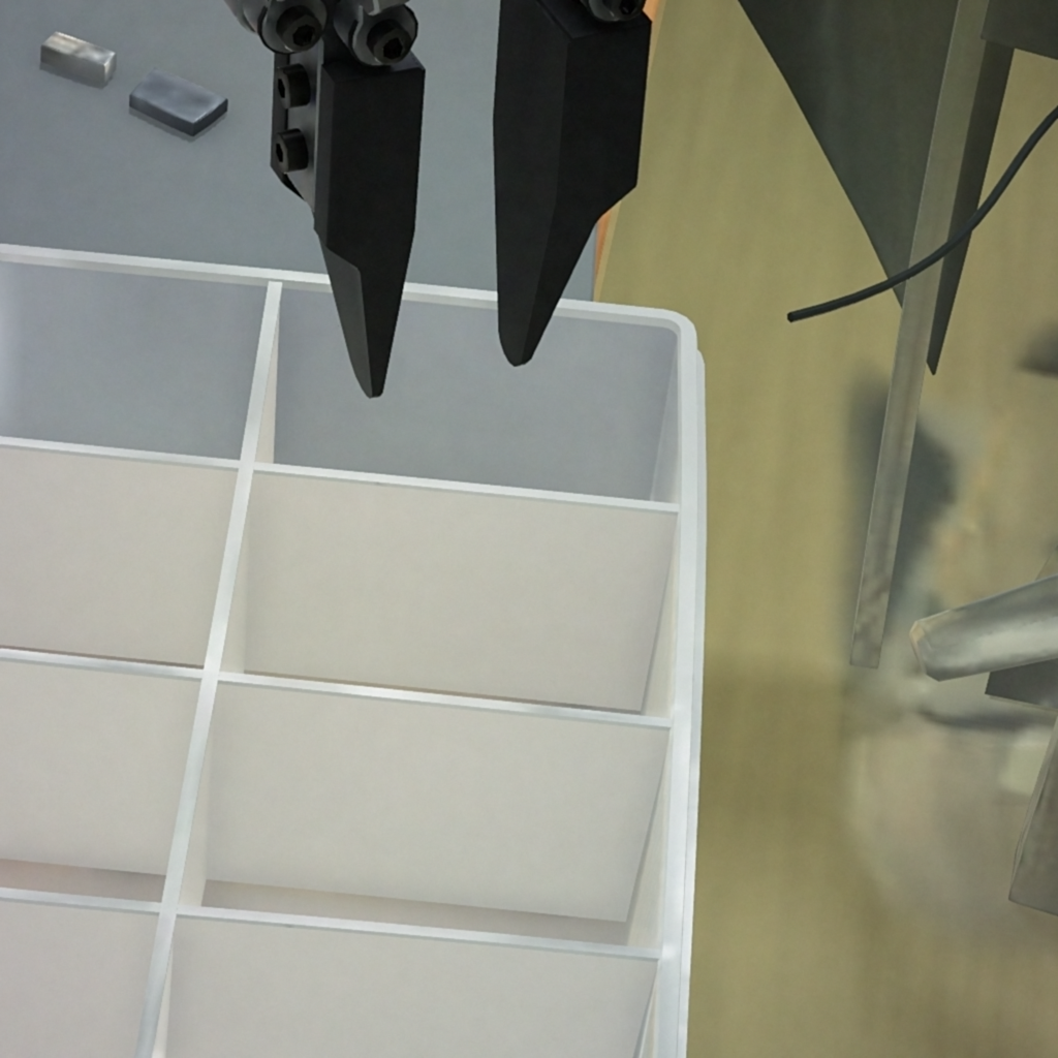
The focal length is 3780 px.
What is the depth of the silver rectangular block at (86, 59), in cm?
67.8
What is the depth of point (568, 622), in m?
0.569
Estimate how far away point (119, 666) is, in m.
0.516
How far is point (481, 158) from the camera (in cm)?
68.8
